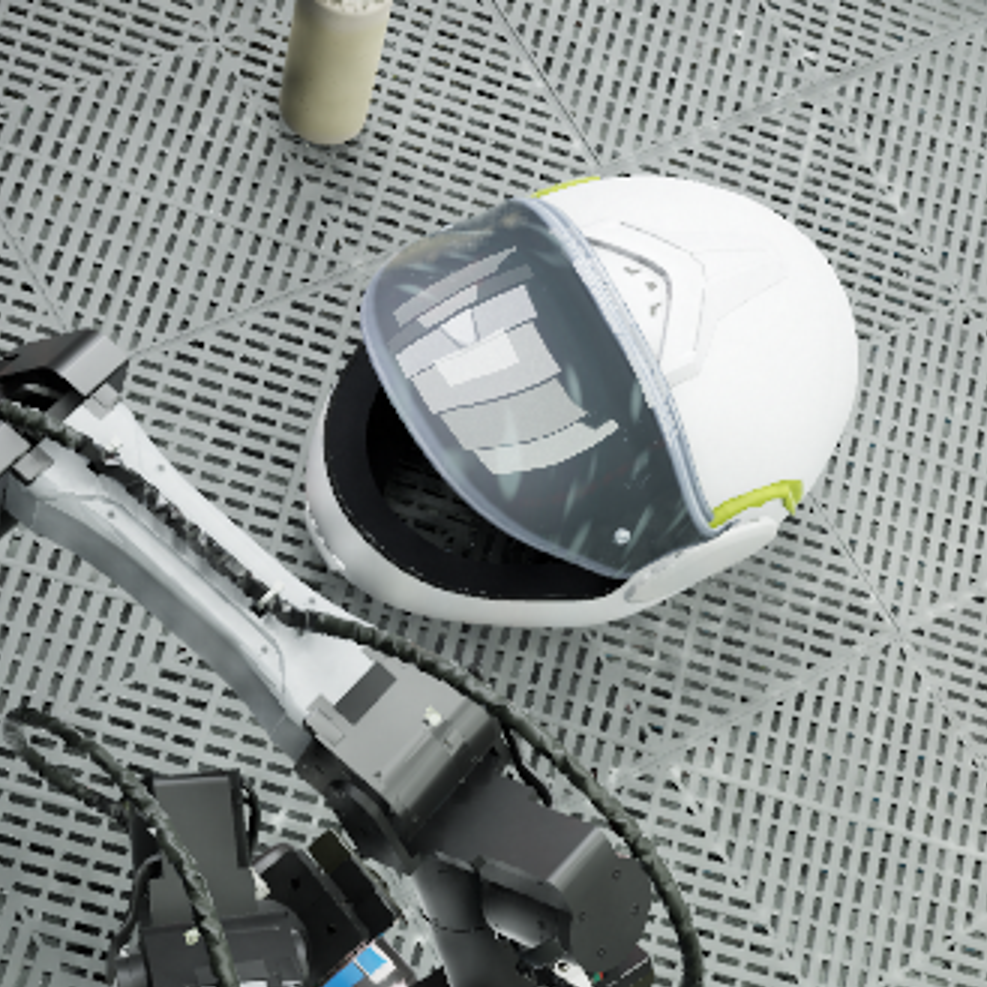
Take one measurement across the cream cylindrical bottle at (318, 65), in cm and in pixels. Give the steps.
Actual span: about 6.0 cm
Edges: (285, 60), (374, 75)
Apparent span = sqrt((374 - 285)^2 + (75 - 60)^2) = 90 px
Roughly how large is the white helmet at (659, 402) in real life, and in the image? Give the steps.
Actual span: about 33.0 cm
Edges: (324, 402), (852, 402)
Apparent span = 852 - 324 = 528 px
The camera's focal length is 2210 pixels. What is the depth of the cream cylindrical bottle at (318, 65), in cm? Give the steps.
Depth = focal length * actual span / apparent span = 2210 * 6.0 / 90 = 147.3 cm
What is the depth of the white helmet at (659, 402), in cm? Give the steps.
Depth = focal length * actual span / apparent span = 2210 * 33.0 / 528 = 138.1 cm
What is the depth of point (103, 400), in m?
1.004
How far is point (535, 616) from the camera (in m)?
1.381
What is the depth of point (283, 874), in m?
1.179
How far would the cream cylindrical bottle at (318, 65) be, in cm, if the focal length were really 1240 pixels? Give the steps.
Depth = focal length * actual span / apparent span = 1240 * 6.0 / 90 = 82.7 cm
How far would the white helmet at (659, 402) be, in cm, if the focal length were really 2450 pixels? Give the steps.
Depth = focal length * actual span / apparent span = 2450 * 33.0 / 528 = 153.1 cm
